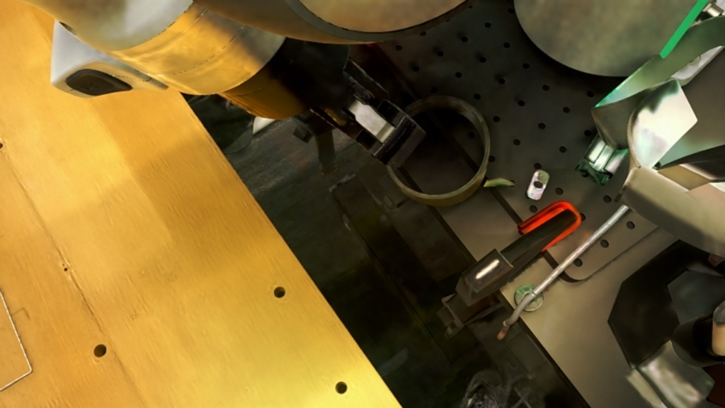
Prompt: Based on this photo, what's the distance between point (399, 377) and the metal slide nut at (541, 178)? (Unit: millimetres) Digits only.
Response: 868

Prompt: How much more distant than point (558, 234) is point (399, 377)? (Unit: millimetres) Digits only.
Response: 808

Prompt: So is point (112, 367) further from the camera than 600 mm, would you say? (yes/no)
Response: no

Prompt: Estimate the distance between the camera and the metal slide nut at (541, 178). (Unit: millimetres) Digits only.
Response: 464

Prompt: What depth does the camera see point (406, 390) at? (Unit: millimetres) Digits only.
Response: 1235

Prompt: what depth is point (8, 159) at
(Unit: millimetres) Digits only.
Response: 488

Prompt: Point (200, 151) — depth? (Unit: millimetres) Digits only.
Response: 484

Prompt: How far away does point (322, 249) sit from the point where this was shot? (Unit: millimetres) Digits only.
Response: 1351

